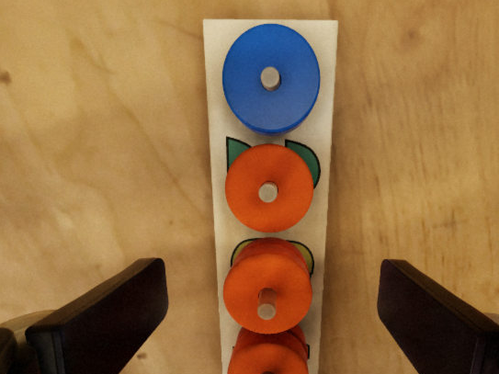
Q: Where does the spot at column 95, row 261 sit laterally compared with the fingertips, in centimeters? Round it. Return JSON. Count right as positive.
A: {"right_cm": -10}
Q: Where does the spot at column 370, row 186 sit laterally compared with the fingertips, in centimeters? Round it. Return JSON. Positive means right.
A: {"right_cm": 5}
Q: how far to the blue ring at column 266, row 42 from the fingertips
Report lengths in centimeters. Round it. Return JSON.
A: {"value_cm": 8}
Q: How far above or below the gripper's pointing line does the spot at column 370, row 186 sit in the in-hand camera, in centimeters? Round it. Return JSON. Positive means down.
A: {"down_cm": -3}
